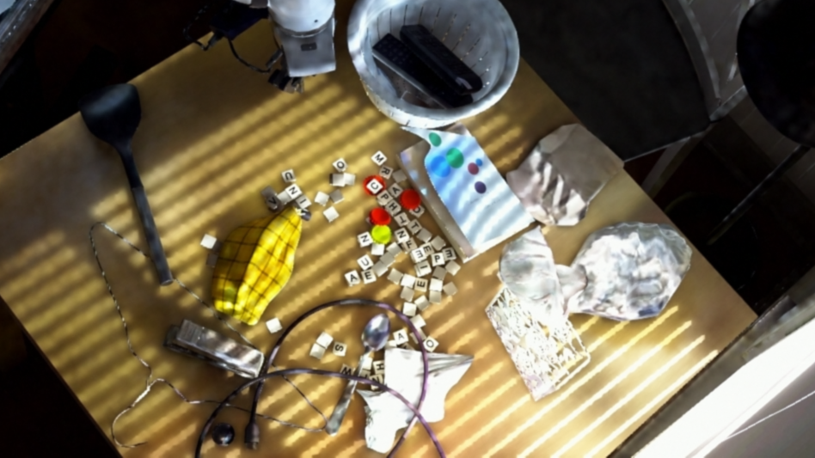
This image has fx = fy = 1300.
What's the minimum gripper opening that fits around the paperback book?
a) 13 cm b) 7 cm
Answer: a
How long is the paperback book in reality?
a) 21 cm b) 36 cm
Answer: a
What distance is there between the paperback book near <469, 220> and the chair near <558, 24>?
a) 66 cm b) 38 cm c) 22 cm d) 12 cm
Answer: a
